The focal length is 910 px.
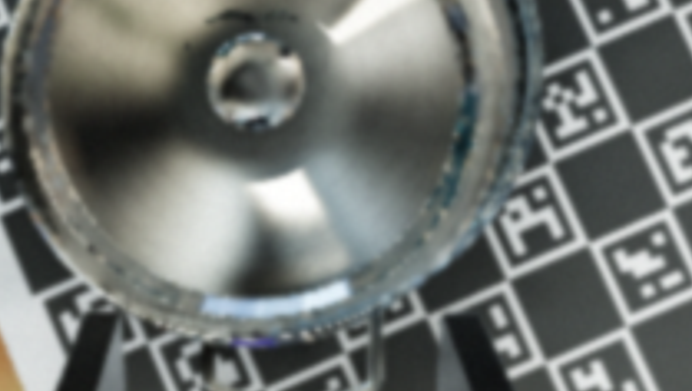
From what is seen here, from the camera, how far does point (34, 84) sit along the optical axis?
172 millimetres

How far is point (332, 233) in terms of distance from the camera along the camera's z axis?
17.9 cm

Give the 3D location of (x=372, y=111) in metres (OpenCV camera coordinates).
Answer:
(0.005, -0.017, 0.179)

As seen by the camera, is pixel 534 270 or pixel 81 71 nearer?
pixel 81 71

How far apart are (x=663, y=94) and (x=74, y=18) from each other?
132 millimetres

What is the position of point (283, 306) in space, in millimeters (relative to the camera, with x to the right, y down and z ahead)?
(-12, 21, 177)

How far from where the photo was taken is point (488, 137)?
18.0cm

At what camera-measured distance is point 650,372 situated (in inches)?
8.46

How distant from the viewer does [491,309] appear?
0.21 meters

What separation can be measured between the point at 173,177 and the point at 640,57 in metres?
0.11

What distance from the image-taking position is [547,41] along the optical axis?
0.21 meters

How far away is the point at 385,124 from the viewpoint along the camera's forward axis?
0.18m

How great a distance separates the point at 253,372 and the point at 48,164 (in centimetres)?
6.9

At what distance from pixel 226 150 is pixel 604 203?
0.09 m

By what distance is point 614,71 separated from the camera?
0.21 metres
